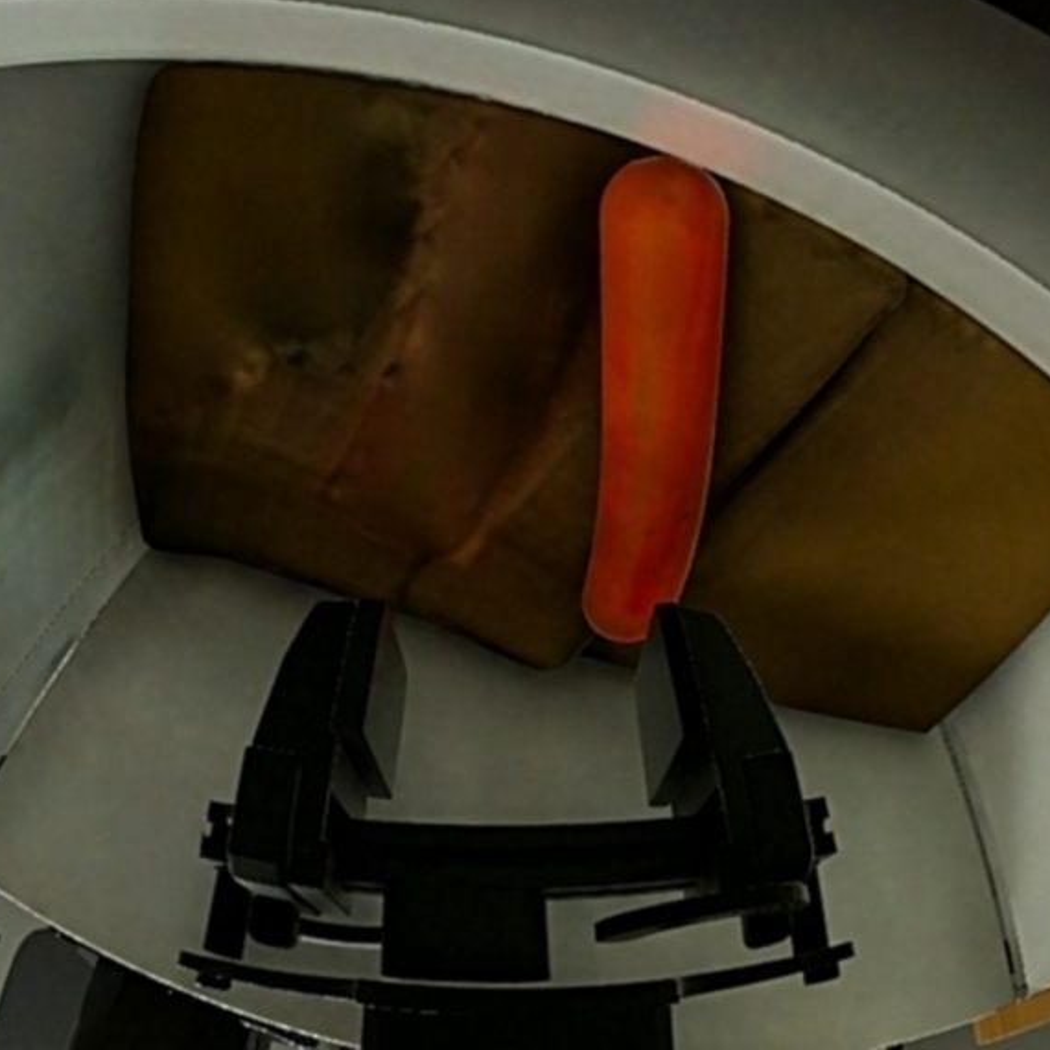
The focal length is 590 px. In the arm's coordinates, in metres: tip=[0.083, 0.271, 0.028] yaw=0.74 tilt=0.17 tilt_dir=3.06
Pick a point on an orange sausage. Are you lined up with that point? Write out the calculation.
Orange sausage: pixel (649, 478)
Going straight down, the gripper lands at: (541, 497)
Offset right in the picture ≈ 0.022 m
Offset up in the picture ≈ 0.020 m
Picture right, in the arm's axes = (cos(yaw), sin(yaw)) = (cos(0.74), sin(0.74)) = (0.738, 0.674)
Picture up, in the arm's axes = (-sin(yaw), cos(yaw)) = (-0.674, 0.738)
Move = offset right · picture right + offset up · picture up = 0.022 · (0.738, 0.674) + 0.020 · (-0.674, 0.738) = (0.003, 0.030) m
Target = tip + move = (0.083, 0.271) + (0.003, 0.030) = (0.086, 0.301) m
Distance to move = √(0.003² + 0.030²) = 0.030 m
Lined up (within 0.02 m)? 0.030 ≥ 0.02, so no
